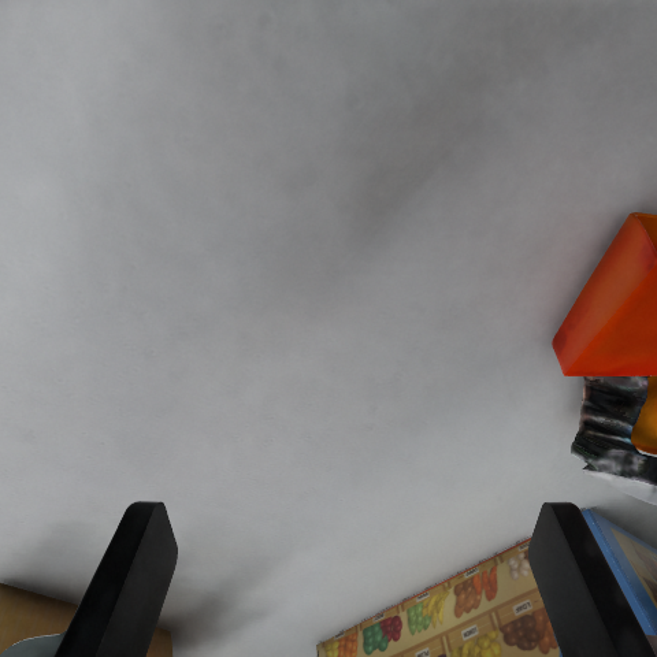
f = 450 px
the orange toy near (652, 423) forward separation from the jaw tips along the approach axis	0.07 metres
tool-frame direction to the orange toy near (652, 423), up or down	down
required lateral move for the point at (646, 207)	right
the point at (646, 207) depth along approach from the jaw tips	0.08 metres
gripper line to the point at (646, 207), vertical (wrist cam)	0.05 metres up
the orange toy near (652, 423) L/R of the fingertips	right
